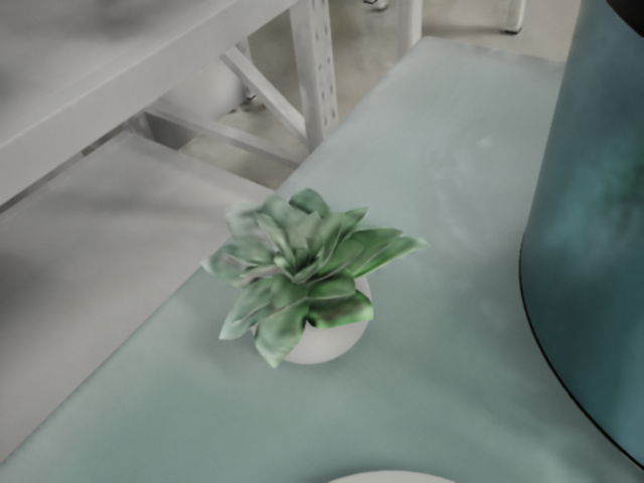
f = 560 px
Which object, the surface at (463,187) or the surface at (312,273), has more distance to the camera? The surface at (463,187)
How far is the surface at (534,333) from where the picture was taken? 27.0 cm
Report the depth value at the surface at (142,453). 27.8 cm
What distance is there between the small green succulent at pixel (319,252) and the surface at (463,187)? 16.8 cm
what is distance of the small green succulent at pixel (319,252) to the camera 26.2 cm
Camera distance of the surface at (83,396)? 30.4 cm
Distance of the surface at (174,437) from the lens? 28.3 cm
